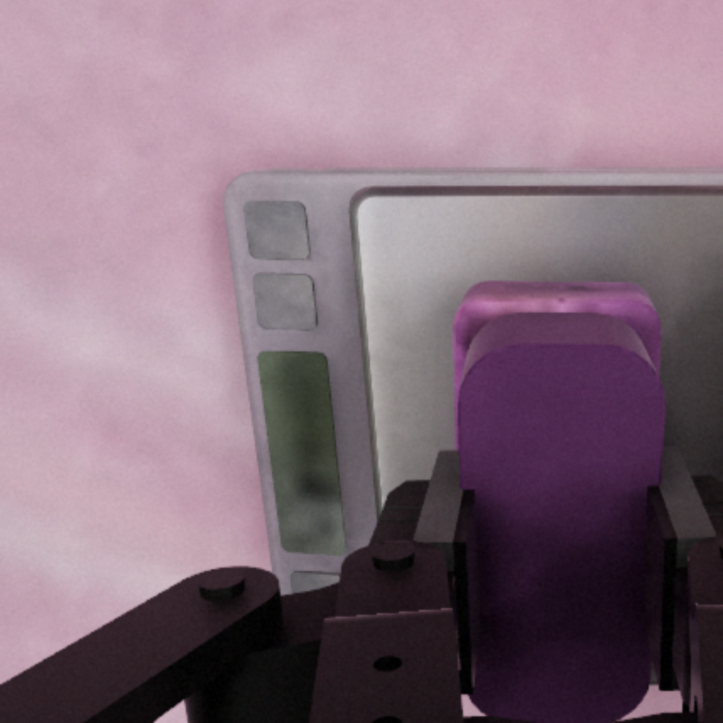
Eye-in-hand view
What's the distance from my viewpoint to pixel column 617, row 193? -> 167 millimetres.
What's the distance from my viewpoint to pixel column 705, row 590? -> 101 millimetres.
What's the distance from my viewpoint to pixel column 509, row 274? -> 174 millimetres.
